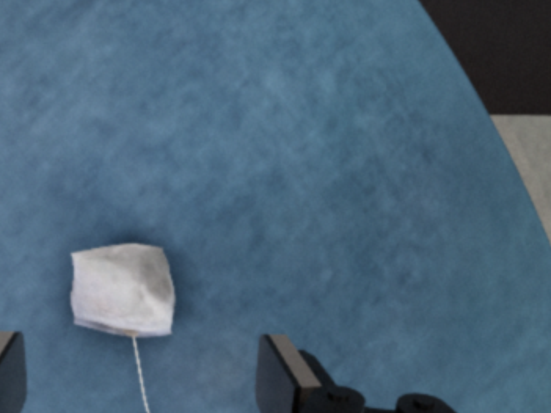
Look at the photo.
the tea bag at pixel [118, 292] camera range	216 millimeters.
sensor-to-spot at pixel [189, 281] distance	257 millimeters.
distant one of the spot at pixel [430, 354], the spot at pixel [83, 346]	The spot at pixel [430, 354].
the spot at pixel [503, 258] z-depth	300 millimeters.
